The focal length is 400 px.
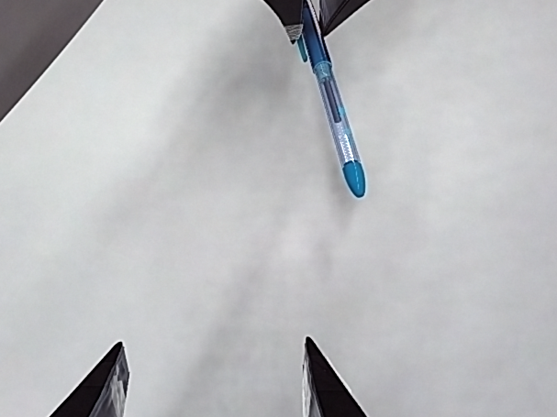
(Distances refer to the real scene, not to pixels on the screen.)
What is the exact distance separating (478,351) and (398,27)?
241mm

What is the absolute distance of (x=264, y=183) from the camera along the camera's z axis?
10.35 inches

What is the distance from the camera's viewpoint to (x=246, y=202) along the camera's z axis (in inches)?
10.12

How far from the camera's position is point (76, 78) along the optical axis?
301 millimetres

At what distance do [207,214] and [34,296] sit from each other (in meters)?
0.113

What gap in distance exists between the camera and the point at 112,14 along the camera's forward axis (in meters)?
0.331

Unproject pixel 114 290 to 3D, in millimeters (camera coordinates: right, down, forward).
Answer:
(-99, 49, 231)

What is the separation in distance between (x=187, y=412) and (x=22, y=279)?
12.9 centimetres

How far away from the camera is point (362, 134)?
0.920 ft

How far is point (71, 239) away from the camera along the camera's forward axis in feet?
0.801

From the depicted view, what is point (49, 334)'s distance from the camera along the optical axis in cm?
21.9

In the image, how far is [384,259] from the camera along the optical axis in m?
0.241

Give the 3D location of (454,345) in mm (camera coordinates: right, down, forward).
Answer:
(93, 75, 221)

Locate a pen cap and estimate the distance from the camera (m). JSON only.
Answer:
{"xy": [309, 35], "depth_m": 0.250}
